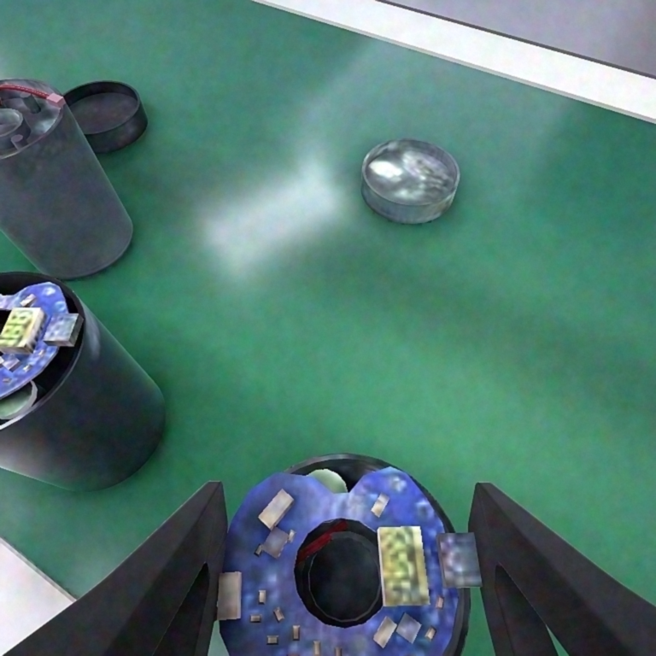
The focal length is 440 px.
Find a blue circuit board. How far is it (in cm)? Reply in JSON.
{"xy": [426, 556], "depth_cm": 9.2}
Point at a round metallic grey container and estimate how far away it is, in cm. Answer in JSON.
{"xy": [429, 176], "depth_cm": 27.4}
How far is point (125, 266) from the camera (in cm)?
25.0
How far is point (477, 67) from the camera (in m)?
0.345
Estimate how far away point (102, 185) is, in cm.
22.4
